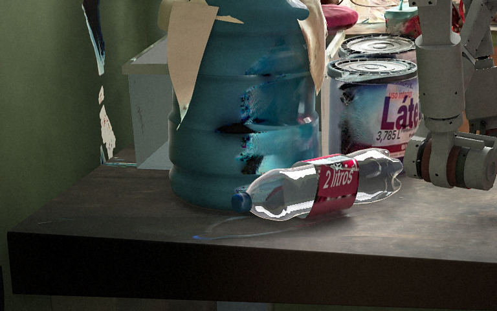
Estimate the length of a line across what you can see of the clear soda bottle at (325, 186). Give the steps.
Real span ≈ 9.3 cm
Opposite edges: (319, 157), (331, 212)
Span in the image = sqrt((331 - 319)^2 + (212 - 157)^2) = 56 px
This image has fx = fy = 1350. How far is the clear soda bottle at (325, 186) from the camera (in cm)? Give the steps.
Distance from the camera = focal length * real span / span in the image = 1350 * 9.3 / 56 = 224.2 cm
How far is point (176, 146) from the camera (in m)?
2.30
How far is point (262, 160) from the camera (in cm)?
224.0
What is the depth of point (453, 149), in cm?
202.9
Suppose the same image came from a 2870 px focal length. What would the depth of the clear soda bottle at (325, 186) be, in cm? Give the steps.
Distance from the camera = focal length * real span / span in the image = 2870 * 9.3 / 56 = 476.6 cm
